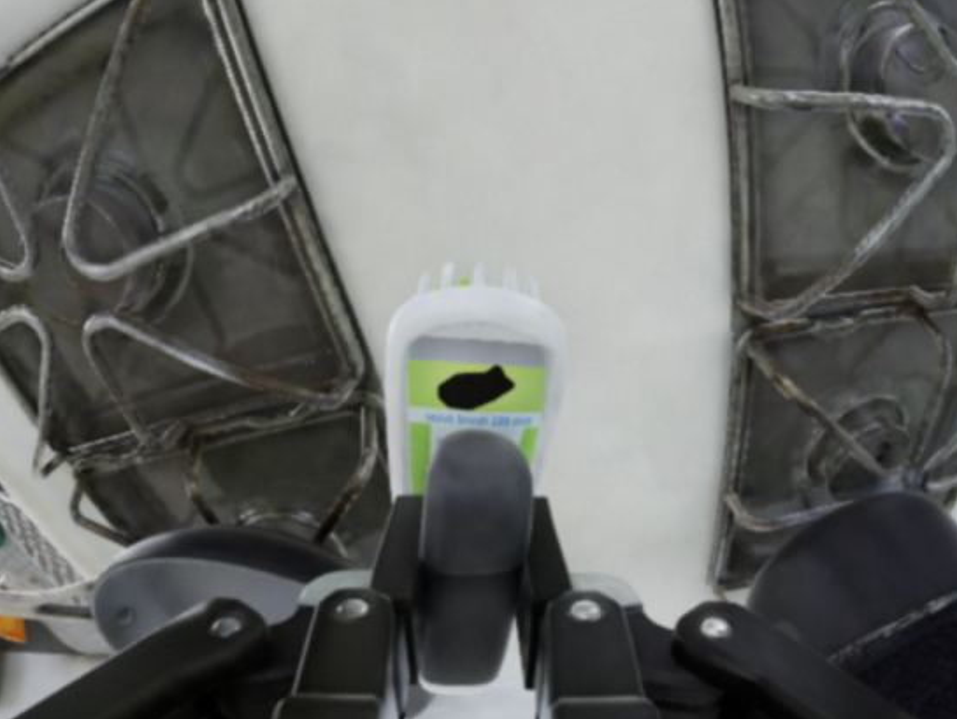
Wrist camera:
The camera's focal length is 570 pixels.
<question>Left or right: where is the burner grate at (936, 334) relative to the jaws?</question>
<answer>right</answer>
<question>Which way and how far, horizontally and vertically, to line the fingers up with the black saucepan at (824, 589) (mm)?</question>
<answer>right 179; down 93</answer>
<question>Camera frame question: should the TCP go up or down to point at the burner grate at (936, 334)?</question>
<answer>up</answer>
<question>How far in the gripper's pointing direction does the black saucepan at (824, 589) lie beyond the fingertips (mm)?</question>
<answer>92</answer>
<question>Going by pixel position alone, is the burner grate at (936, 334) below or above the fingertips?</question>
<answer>above</answer>
